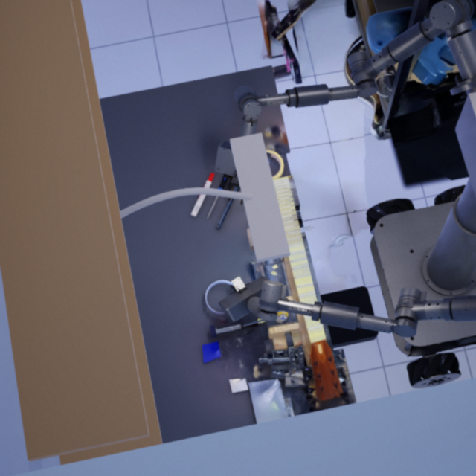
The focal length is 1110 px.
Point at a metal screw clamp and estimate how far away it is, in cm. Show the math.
Position in the image: (285, 355)
Edges: (281, 349), (282, 378)
Apparent size = √((282 - 281)² + (378 - 349)²) = 29 px
Actual size ≈ 8.1 cm
Distance from the camera = focal length × actual size / apparent size = 1110 × 8.1 / 29 = 310.0 cm
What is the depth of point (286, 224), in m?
3.225
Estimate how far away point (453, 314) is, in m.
2.825
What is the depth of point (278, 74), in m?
4.388
